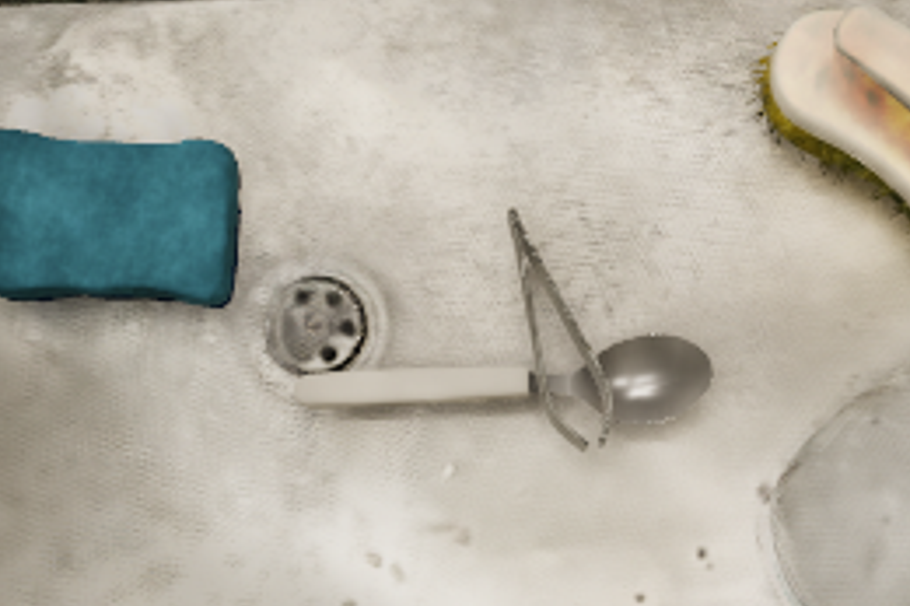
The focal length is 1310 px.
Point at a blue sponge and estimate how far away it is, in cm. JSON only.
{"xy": [99, 194], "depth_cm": 56.3}
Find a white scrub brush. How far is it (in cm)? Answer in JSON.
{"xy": [890, 82], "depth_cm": 52.3}
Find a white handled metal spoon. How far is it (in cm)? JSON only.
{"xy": [519, 387], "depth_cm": 56.4}
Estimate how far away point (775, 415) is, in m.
0.583
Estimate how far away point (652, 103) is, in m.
0.600
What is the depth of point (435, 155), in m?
0.595
